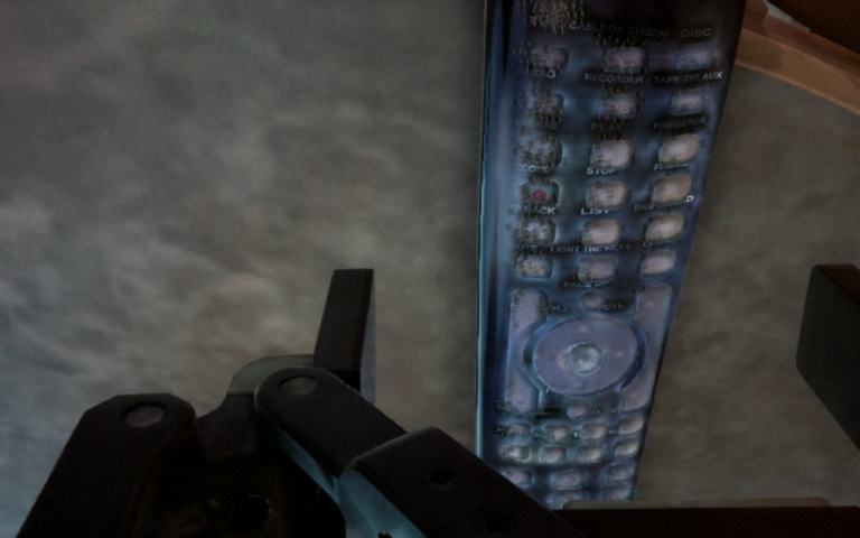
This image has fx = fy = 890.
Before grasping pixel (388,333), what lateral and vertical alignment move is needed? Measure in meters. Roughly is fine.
0.04 metres left and 0.04 metres down

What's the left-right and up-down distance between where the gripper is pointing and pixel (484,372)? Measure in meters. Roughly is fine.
0.01 metres left and 0.04 metres down

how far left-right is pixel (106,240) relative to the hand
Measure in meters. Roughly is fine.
0.11 metres left

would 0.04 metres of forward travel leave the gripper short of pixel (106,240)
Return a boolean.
true

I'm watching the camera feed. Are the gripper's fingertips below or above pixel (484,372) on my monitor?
above

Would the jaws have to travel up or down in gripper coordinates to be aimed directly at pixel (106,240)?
down

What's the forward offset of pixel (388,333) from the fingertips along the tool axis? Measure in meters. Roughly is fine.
roughly 0.06 metres

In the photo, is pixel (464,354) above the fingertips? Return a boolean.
false

